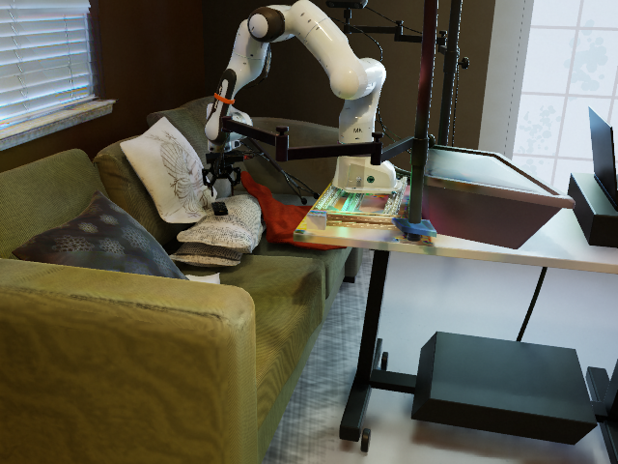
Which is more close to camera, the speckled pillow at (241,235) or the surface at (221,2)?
the speckled pillow at (241,235)

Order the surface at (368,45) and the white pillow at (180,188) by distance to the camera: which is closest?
the white pillow at (180,188)

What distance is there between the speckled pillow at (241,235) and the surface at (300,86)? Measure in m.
1.74 metres

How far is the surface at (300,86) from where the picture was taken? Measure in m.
3.68 metres

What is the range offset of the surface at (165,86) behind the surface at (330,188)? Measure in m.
1.30 metres

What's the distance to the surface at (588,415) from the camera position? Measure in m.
1.89 metres

